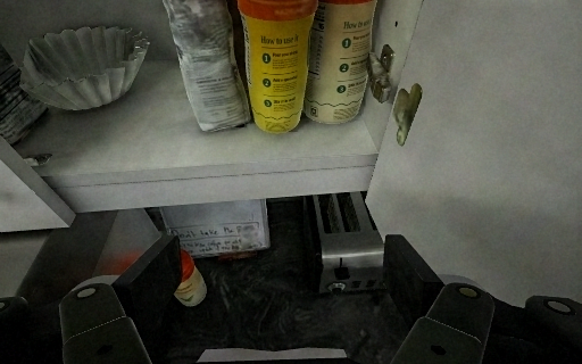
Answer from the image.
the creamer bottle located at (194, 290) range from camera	26.8 inches
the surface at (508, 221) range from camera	6.3 inches
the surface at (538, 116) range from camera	5.3 inches
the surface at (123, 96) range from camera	17.0 inches
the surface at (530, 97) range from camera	5.4 inches
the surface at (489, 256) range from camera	6.9 inches
